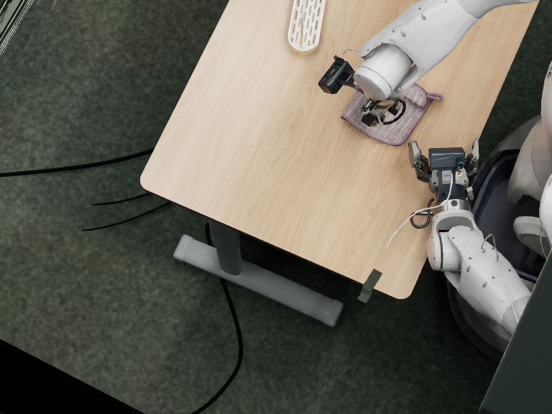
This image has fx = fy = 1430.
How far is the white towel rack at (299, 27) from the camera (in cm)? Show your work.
Actual size ≈ 6.7 cm
Opposite edges: (289, 23), (321, 29)
Size in the image = sqrt((321 - 289)^2 + (29 - 23)^2) = 33 px
Distance from the camera = focal length * actual size / size in the image = 1430 * 6.7 / 33 = 290.3 cm
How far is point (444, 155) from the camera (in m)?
2.705
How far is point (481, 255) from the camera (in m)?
2.662
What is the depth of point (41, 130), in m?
3.619
